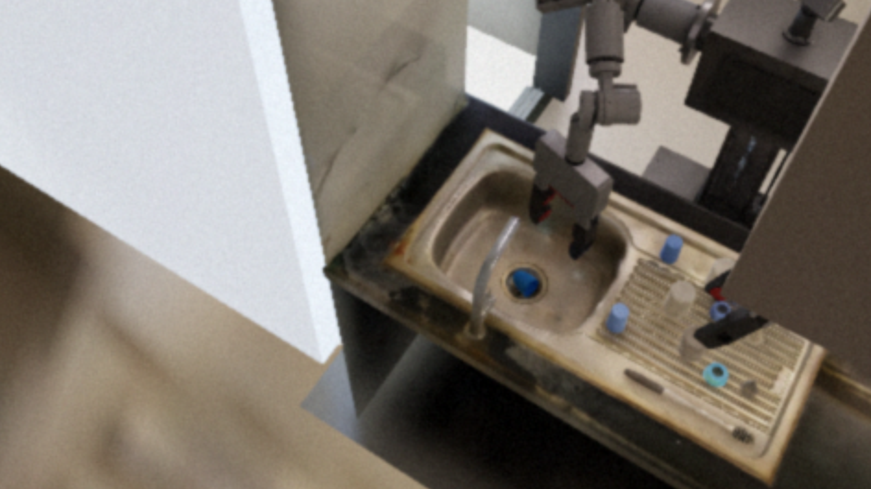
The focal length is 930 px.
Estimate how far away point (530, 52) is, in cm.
366.2
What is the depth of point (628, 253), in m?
2.129
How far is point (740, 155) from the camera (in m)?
2.542
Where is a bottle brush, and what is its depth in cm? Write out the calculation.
Pixel: (746, 436)
Opposite edges: (623, 373), (754, 440)
Span in pixels = √((754 - 623)² + (440 - 373)²) = 147 px
Physical span ≈ 28.4 cm
Distance = focal length × physical span / span in pixels = 930 × 28.4 / 147 = 179.7 cm
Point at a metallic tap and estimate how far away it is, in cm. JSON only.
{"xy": [486, 303], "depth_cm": 195.4}
